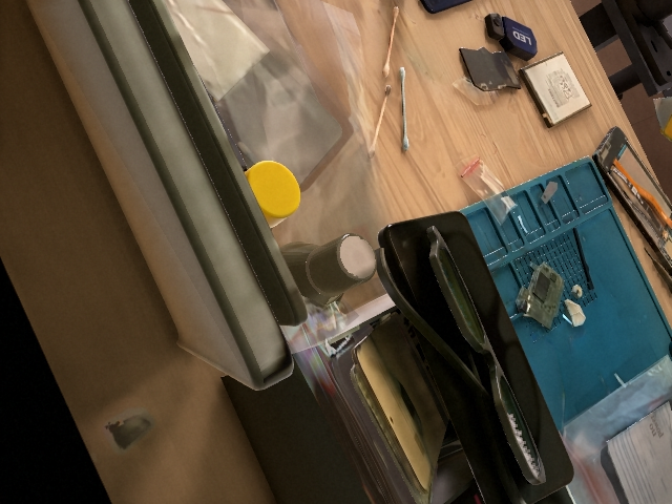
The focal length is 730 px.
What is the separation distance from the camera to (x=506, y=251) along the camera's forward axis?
573 mm

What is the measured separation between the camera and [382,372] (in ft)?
1.180

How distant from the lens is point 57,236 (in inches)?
14.64

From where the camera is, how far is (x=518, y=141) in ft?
2.089

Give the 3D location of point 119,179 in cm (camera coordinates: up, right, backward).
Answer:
(3.4, -10.2, -34.3)

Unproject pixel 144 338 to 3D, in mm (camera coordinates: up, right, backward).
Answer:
(-45, -100, -383)

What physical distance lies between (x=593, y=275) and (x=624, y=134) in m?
0.183

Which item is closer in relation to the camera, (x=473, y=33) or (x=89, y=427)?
(x=89, y=427)

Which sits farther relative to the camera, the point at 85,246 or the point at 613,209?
the point at 613,209

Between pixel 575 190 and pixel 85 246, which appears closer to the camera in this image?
pixel 85 246

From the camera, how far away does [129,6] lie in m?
0.236

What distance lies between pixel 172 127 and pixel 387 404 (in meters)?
0.173

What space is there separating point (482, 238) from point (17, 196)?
1.105 ft

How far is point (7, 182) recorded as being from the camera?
0.366 metres

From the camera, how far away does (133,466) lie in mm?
359

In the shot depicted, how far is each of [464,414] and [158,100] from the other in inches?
8.42

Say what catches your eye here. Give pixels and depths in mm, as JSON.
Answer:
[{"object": "small zip bag", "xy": [475, 176], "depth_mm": 580}, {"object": "open black phone", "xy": [649, 219], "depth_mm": 721}, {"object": "long grey slab", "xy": [112, 79], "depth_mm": 234}, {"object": "white phone battery", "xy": [555, 90], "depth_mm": 688}]

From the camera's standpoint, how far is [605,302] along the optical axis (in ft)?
2.079
